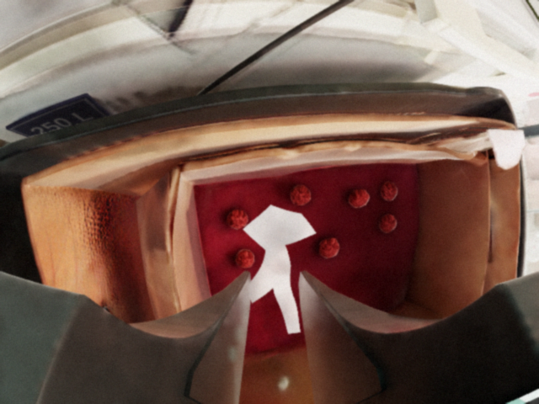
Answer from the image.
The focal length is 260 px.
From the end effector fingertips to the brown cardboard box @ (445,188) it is 342 millimetres.
